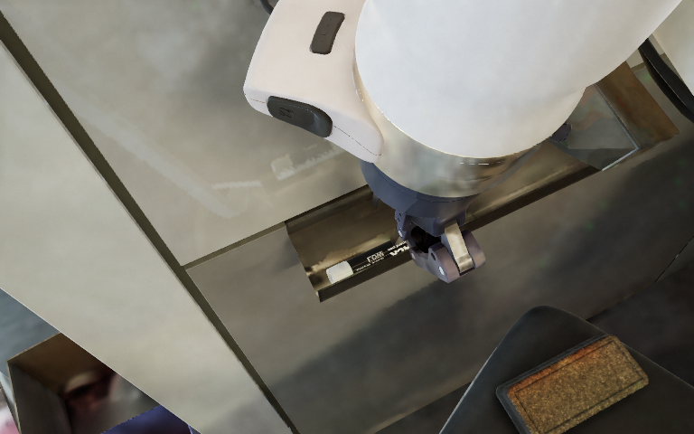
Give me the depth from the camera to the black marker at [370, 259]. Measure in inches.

About 17.1 inches

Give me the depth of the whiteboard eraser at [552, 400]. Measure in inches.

About 18.8 inches

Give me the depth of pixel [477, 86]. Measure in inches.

About 5.8 inches

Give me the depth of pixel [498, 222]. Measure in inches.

About 26.0 inches

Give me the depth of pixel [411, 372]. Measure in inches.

About 38.9 inches

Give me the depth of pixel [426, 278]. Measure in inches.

About 27.2 inches

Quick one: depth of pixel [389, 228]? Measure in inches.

About 18.5 inches

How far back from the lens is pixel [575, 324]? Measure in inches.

About 21.8 inches

